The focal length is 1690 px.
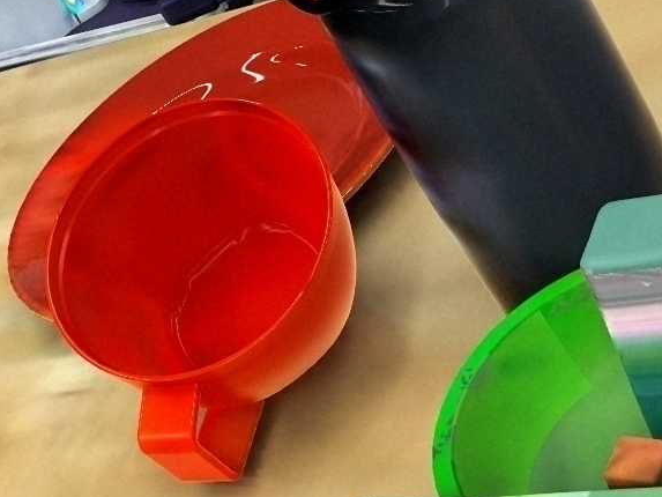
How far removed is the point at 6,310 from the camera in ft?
3.14

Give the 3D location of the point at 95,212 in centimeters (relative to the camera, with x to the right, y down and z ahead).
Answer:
(-11.0, -1.7, 78.3)

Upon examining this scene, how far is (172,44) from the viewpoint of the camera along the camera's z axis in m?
1.10

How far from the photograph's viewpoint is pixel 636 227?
1.825 ft

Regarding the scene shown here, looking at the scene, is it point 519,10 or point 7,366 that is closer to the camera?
point 519,10

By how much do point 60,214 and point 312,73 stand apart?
0.25 m

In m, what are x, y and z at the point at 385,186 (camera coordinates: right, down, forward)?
(0.027, -0.031, 0.855)

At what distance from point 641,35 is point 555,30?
0.26m

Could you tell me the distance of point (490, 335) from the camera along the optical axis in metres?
0.63

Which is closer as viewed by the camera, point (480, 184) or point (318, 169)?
point (480, 184)

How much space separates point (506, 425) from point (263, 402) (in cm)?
17.2

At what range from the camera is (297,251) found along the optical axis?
2.646 ft

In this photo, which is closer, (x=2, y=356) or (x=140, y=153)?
(x=140, y=153)

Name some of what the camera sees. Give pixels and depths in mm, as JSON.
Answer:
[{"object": "large red cup", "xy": [233, 296], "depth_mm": 808}]

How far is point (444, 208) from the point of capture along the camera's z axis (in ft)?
2.10

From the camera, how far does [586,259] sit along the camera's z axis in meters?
0.56

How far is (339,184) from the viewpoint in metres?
0.84

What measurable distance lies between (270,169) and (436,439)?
22.9 cm
